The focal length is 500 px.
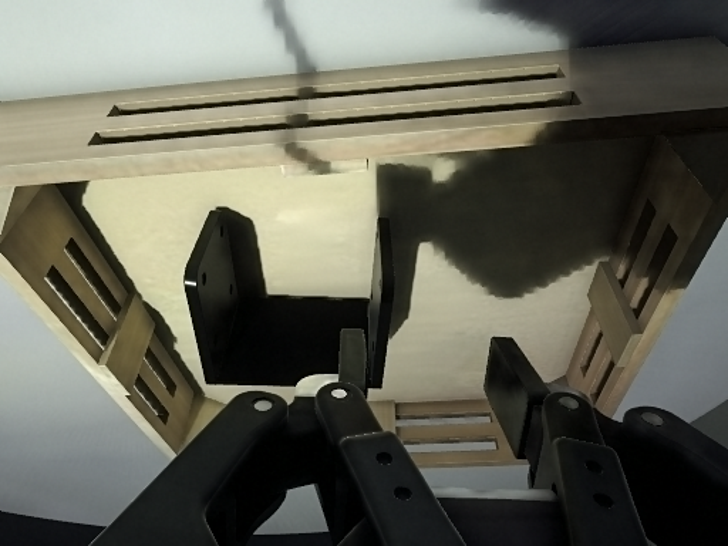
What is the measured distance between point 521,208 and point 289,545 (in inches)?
37.11

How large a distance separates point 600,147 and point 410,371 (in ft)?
0.666

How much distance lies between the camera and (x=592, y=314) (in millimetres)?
309

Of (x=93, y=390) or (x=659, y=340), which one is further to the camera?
(x=93, y=390)

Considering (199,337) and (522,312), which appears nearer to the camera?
(199,337)

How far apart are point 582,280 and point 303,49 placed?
0.665 feet

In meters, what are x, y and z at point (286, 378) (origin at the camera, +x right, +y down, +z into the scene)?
(-0.039, 0.054, 0.251)

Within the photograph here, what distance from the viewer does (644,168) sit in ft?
0.767

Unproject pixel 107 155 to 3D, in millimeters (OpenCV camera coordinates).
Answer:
(-89, -41, 172)

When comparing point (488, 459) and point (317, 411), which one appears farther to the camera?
point (488, 459)

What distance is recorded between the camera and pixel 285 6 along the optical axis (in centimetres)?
18.4

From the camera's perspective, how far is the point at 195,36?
19.2 cm

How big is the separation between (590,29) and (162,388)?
1.038ft

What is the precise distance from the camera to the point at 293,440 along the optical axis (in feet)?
0.374

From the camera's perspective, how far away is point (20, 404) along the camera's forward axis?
0.401 metres

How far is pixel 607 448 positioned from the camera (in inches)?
3.98

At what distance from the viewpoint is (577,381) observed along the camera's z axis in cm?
34.1

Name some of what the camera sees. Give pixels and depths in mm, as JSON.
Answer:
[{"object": "black angular bracket", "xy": [239, 354], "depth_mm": 262}]
